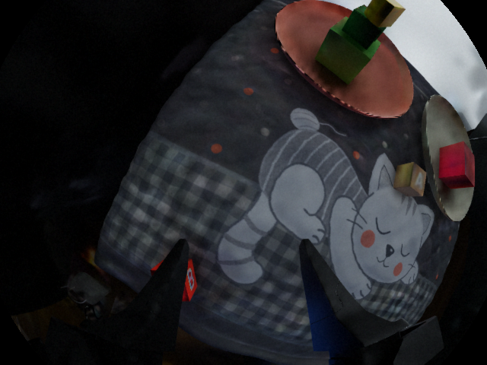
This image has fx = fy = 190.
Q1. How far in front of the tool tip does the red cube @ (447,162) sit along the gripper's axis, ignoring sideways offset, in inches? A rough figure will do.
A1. I'd say 3 in.

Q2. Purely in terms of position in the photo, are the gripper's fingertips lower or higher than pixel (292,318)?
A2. In the photo, the gripper's fingertips appear higher than pixel (292,318).

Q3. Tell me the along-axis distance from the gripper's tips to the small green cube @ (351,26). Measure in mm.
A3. 117 mm more.

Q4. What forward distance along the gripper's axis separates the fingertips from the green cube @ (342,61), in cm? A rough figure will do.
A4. 13 cm in the pointing direction.

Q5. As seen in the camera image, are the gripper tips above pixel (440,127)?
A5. Nope.

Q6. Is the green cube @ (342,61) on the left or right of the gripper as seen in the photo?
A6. Right, judging by the image.

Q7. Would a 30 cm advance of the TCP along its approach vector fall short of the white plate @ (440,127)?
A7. nope

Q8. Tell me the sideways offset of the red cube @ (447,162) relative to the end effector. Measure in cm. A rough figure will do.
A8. Approximately 29 cm to the right.

